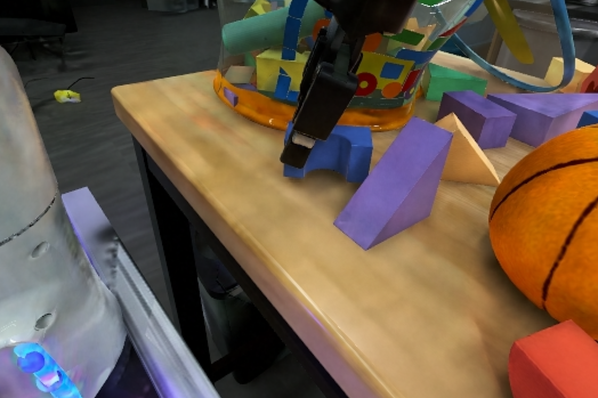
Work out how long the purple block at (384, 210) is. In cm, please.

It's 10.3 cm long.

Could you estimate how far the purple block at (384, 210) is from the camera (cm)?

Approximately 27.5 cm.

